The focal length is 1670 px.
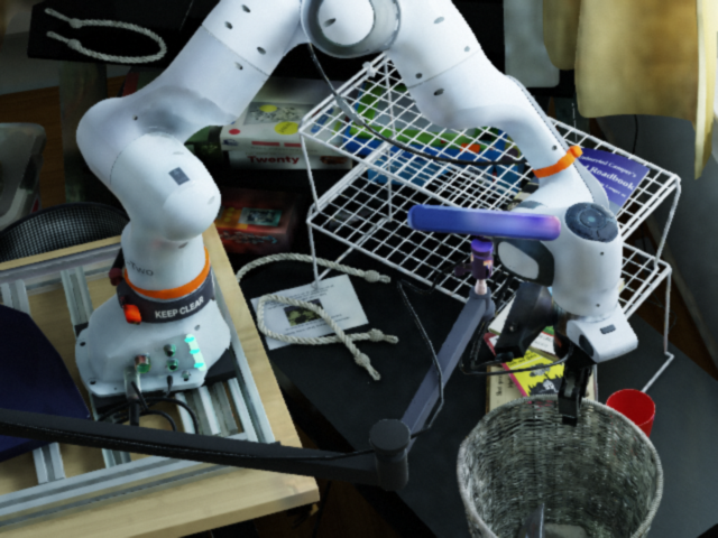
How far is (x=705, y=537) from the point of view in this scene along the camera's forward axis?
2.53m

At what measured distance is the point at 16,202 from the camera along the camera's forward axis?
348.5cm

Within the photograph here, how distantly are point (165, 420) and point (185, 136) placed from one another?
1.404 feet

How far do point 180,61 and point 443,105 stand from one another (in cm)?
34.3

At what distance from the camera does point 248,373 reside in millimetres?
2382

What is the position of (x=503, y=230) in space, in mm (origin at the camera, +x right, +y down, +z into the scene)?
(164, -44, 1895)

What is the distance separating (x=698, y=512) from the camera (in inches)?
100.13

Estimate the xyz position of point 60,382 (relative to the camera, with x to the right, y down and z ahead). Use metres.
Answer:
(-0.423, 0.161, 2.357)

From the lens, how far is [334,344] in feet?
9.32

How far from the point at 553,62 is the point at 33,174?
1.22 metres

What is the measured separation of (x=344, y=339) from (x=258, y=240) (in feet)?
2.38

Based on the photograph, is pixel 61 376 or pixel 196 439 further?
pixel 61 376

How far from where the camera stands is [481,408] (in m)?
2.72

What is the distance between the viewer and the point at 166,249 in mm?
2195

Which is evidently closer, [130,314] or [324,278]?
[130,314]

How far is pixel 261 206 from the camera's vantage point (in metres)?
3.53

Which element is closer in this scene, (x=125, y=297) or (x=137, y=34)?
(x=125, y=297)
